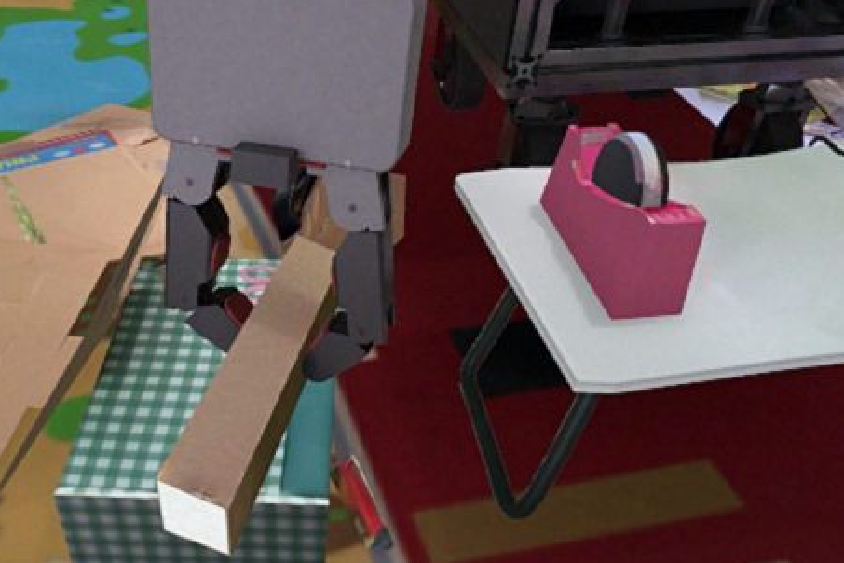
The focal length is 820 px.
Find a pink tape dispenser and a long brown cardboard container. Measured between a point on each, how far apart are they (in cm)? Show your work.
Pink tape dispenser: pixel (628, 185), depth: about 64.0 cm
Long brown cardboard container: pixel (213, 465), depth: about 54.3 cm
Difference in the image plane: about 37.3 cm
Depth difference = 64.0 - 54.3 = 9.7 cm
Total distance = sqrt(difference in the image plane^2 + depth difference^2) = sqrt(37.3^2 + 9.7^2) = 38.5 cm
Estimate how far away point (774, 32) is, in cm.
94.0
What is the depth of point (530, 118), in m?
1.019
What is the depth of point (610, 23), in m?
0.968
